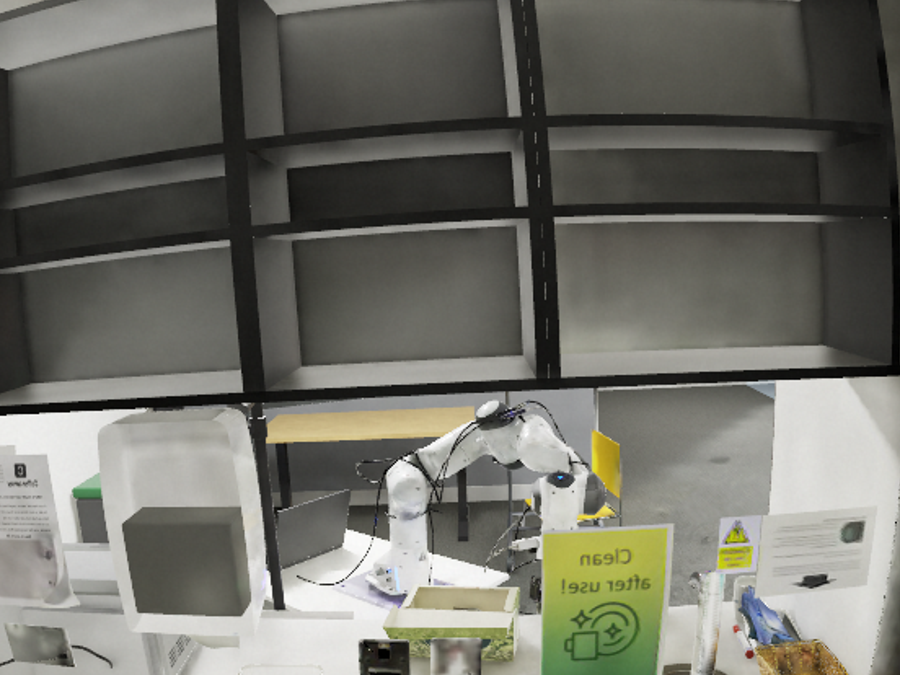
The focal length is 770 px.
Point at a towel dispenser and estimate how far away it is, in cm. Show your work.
Pixel: (149, 493)
Opposite edges: (107, 533), (262, 518)
Size in the image = sqrt((262 - 107)^2 + (533 - 518)^2) = 156 px
True size ≈ 27.7 cm
Distance from the camera = focal length * true size / size in the image = 770 * 27.7 / 156 = 136.7 cm
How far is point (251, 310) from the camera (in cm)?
115.2
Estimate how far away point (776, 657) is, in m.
1.379
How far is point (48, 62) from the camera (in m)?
1.380
